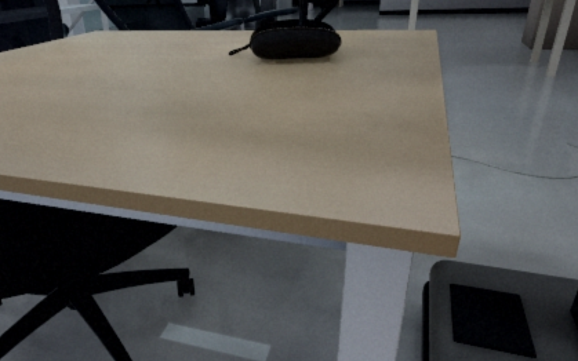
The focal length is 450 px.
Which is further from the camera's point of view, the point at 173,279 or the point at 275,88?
the point at 173,279

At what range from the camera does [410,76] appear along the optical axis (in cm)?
73.1

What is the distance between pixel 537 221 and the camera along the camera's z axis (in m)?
1.842

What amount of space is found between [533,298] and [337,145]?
882 mm

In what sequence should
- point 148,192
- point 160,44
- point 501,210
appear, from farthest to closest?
point 501,210 → point 160,44 → point 148,192

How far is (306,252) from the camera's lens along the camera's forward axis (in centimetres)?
161.1

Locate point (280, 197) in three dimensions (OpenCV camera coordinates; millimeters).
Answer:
(-7, 14, 355)

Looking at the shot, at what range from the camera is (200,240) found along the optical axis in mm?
1670

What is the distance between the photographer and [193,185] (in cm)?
37.5

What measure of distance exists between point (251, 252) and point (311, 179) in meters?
1.253

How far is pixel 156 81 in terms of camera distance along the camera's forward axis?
0.731 m

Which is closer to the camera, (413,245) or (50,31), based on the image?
(413,245)

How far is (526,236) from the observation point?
5.708 ft

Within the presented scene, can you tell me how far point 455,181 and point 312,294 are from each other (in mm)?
1075

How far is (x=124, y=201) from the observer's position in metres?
0.368

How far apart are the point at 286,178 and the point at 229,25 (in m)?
1.192

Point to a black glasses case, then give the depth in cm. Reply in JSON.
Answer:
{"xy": [283, 47], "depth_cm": 83.6}

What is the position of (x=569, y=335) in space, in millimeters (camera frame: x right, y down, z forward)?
(575, 324, 1003)
